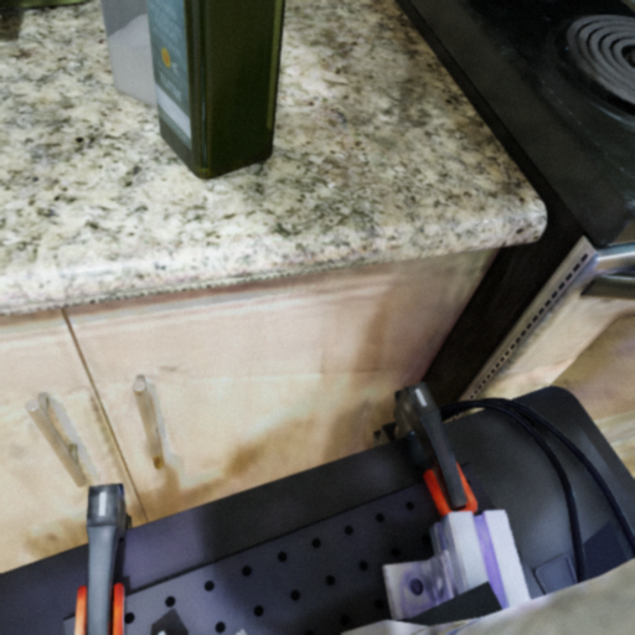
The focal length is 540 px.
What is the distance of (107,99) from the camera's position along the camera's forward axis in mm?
471

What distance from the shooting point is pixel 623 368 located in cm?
69.9

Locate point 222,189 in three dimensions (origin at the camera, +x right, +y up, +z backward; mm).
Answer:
(-75, 101, -426)

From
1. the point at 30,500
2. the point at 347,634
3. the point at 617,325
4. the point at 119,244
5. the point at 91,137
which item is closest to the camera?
the point at 347,634

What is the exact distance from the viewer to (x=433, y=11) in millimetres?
599

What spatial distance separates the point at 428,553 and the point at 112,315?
12.39 inches

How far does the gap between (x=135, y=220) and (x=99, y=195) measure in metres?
0.037

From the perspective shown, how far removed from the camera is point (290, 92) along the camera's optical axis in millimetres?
517

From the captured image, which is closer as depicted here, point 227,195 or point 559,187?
point 227,195

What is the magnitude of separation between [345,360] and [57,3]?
0.481 meters

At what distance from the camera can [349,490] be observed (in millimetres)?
415

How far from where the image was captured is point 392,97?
0.537m

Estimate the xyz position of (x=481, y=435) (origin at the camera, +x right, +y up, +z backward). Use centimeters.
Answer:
(13.9, -10.0, -45.8)

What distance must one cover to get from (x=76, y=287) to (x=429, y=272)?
33.3cm

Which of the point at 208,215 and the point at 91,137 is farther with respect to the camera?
the point at 91,137

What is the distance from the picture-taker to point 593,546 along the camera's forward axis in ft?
1.366

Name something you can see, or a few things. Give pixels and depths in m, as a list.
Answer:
- dark green glass bottle (205, 52): 0.343 m

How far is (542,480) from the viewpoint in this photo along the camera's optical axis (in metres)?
0.443
